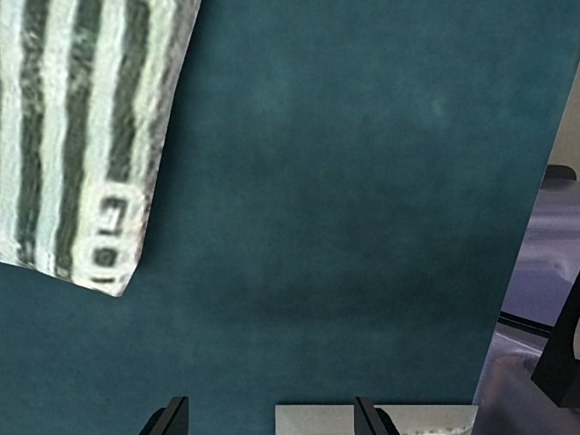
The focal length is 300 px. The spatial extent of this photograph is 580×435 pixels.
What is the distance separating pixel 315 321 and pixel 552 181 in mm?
821

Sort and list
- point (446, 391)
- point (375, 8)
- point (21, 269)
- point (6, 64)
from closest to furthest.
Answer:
point (6, 64)
point (375, 8)
point (21, 269)
point (446, 391)

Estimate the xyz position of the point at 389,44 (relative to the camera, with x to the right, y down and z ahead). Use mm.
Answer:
(57, -100, 175)

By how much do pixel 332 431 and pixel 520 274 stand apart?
1.830 ft

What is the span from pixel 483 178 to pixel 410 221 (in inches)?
2.12

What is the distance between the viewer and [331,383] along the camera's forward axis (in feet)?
0.832

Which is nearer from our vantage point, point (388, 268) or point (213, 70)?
point (213, 70)

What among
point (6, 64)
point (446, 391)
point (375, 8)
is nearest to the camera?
point (6, 64)

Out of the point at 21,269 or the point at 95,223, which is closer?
the point at 95,223

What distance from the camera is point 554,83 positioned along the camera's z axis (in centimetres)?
18.6

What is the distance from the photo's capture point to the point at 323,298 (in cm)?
22.6

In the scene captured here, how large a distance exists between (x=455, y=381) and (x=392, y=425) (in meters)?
0.168

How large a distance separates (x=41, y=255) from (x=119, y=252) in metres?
0.039

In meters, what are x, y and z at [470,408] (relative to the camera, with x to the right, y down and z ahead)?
(0.159, 0.169, 0.263)

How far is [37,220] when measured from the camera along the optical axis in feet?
0.493

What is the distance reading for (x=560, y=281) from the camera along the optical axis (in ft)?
1.933

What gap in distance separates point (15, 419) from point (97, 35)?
1.067 ft

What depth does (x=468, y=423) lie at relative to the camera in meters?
0.264

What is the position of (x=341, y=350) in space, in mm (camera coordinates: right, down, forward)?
(42, 110, 243)

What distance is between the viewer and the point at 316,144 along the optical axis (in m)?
0.190

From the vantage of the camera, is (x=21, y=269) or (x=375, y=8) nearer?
(x=375, y=8)

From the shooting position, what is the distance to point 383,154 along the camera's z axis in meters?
0.194

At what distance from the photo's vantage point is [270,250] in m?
0.211
